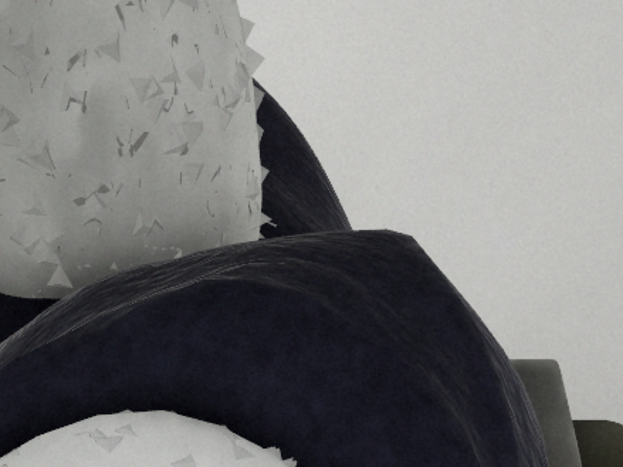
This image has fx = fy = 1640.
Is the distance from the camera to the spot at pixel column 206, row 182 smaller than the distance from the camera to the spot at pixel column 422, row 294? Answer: No.
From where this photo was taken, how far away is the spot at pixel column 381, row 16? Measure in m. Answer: 0.321 m.
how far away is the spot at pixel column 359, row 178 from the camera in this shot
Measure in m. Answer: 0.312 m.
